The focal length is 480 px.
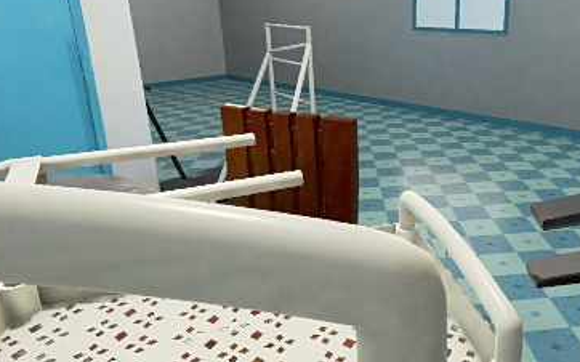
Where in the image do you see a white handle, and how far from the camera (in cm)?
[8,250], 7.6 cm

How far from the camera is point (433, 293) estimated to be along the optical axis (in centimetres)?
6.5

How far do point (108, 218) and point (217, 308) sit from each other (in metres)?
0.314

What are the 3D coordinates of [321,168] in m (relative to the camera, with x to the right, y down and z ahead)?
(0.085, -0.029, 1.098)

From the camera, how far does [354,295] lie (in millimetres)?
65

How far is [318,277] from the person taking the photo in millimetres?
66

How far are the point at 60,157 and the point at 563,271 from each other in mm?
553

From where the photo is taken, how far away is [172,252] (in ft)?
0.231

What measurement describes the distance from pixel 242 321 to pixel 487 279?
0.177 m

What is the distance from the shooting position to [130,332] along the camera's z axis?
0.363 metres

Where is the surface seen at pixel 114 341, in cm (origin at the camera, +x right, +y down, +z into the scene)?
(-10.3, 10.2, 35.6)

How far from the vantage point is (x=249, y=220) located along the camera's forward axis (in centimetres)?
7.0

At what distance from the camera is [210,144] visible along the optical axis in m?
0.663

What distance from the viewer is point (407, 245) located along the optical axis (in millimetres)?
67
